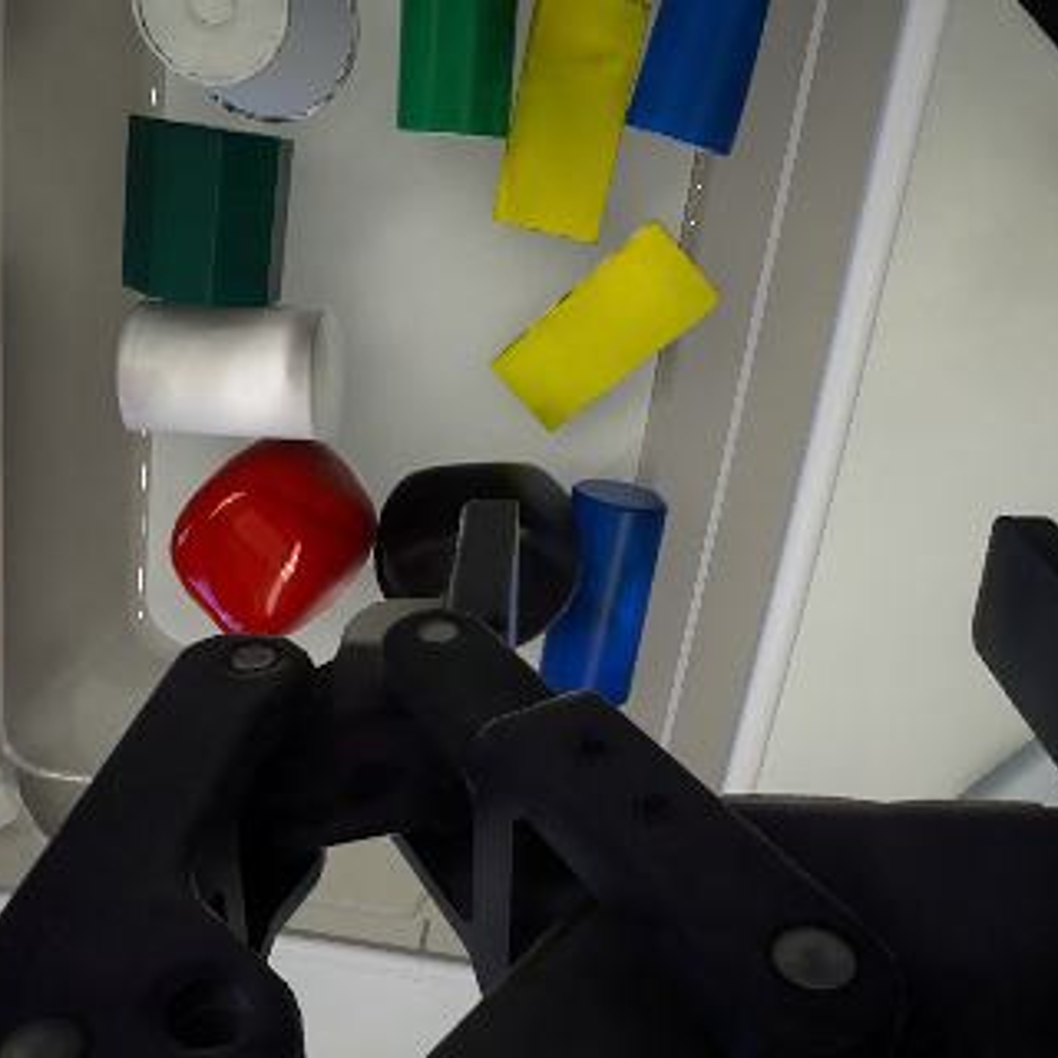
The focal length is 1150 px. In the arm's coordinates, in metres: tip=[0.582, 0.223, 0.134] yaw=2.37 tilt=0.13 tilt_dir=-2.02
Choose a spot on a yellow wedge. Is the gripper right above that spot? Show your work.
Yellow wedge: pixel (636, 292)
Spot straight below the gripper: (672, 364)
Offset right in the image ≈ -0.012 m
Offset up in the image ≈ 0.023 m
Image right, in the arm's axes = (cos(yaw), sin(yaw)) = (cos(2.37), sin(2.37)) = (-0.717, 0.697)
Image up, in the arm's axes = (-sin(yaw), cos(yaw)) = (-0.697, -0.717)
Move = offset right · image right + offset up · image up = -0.012 · (-0.717, 0.697) + 0.023 · (-0.697, -0.717) = (-0.007, -0.025) m
Goal = tip + move = (0.582, 0.223) + (-0.007, -0.025) = (0.575, 0.198) m
Length of the move = √((-0.007)² + (-0.025)²) = 0.026 m
Lined up (within 0.02 m)? 0.026 ≥ 0.02, so no
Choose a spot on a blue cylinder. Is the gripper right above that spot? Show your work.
Blue cylinder: pixel (669, 84)
Spot straight below the gripper: (672, 364)
Offset right in the image ≈ -0.007 m
Offset up in the image ≈ 0.074 m
Image right, in the arm's axes = (cos(yaw), sin(yaw)) = (cos(2.37), sin(2.37)) = (-0.717, 0.697)
Image up, in the arm's axes = (-sin(yaw), cos(yaw)) = (-0.697, -0.717)
Move = offset right · image right + offset up · image up = -0.007 · (-0.717, 0.697) + 0.074 · (-0.697, -0.717) = (-0.047, -0.058) m
Goal = tip + move = (0.582, 0.223) + (-0.047, -0.058) = (0.535, 0.165) m
Length of the move = √((-0.047)² + (-0.058)²) = 0.075 m
Lined up (within 0.02 m)? 0.075 ≥ 0.02, so no
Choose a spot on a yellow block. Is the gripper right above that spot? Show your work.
Yellow block: pixel (563, 150)
Spot straight below the gripper: (672, 364)
Offset right in the image ≈ -0.033 m
Offset up in the image ≈ 0.058 m
Image right, in the arm's axes = (cos(yaw), sin(yaw)) = (cos(2.37), sin(2.37)) = (-0.717, 0.697)
Image up, in the arm's axes = (-sin(yaw), cos(yaw)) = (-0.697, -0.717)
Move = offset right · image right + offset up · image up = -0.033 · (-0.717, 0.697) + 0.058 · (-0.697, -0.717) = (-0.017, -0.065) m
Goal = tip + move = (0.582, 0.223) + (-0.017, -0.065) = (0.565, 0.158) m
Length of the move = √((-0.017)² + (-0.065)²) = 0.067 m
Lined up (within 0.02 m)? 0.067 ≥ 0.02, so no
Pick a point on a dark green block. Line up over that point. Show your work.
Dark green block: pixel (233, 233)
Spot straight below the gripper: (672, 364)
Offset right in the image ≈ -0.116 m
Offset up in the image ≈ 0.036 m
Image right, in the arm's axes = (cos(yaw), sin(yaw)) = (cos(2.37), sin(2.37)) = (-0.717, 0.697)
Image up, in the arm's axes = (-sin(yaw), cos(yaw)) = (-0.697, -0.717)
Move = offset right · image right + offset up · image up = -0.116 · (-0.717, 0.697) + 0.036 · (-0.697, -0.717) = (0.058, -0.107) m
Goal = tip + move = (0.582, 0.223) + (0.058, -0.107) = (0.640, 0.116) m
Length of the move = √(0.058² + (-0.107)²) = 0.122 m
Lined up already (within 0.02 m)? 0.122 ≥ 0.02, so no
